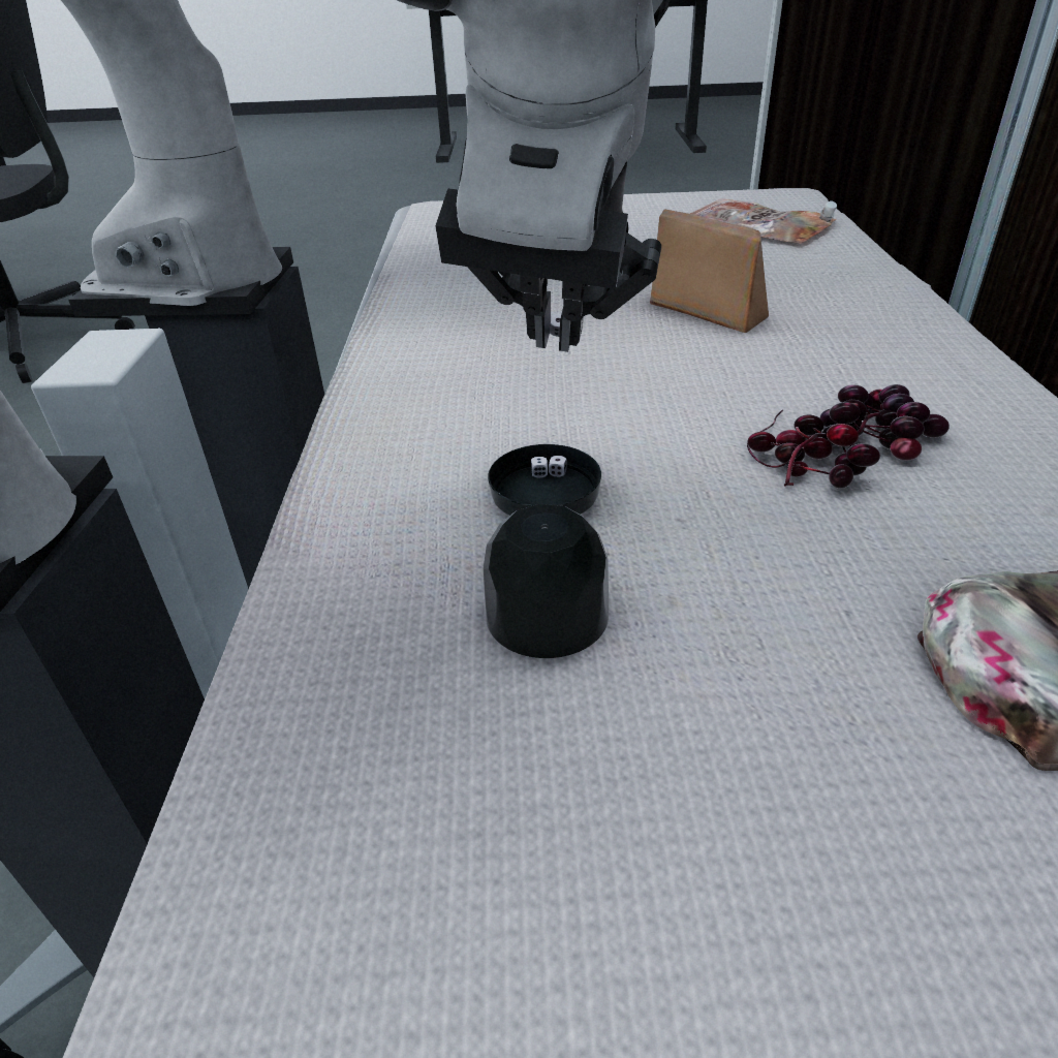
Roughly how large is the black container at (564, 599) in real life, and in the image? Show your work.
Actual size ≈ 8.7 cm
Edge pixels: (545, 504), (545, 658)
Apparent size = 658 − 504 = 154 px
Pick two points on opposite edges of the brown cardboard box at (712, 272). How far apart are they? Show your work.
Actual size ≈ 9.5 cm
Edge pixels: (701, 319), (724, 222)
Apparent size = √((724 − 701)² + (319 − 222)²) = 100 px
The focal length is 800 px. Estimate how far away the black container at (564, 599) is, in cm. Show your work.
Depth = focal length × actual size / apparent size = 800 × 8.7 / 154 = 45.2 cm
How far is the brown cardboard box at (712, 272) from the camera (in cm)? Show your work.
Depth = focal length × actual size / apparent size = 800 × 9.5 / 100 = 76.0 cm
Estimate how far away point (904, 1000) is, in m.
0.304
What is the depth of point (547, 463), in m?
0.588
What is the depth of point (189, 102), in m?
0.799
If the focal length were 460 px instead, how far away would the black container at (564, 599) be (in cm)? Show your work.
Depth = focal length × actual size / apparent size = 460 × 8.7 / 154 = 26.0 cm
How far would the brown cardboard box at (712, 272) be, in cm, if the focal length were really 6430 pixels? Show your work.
Depth = focal length × actual size / apparent size = 6430 × 9.5 / 100 = 610.9 cm
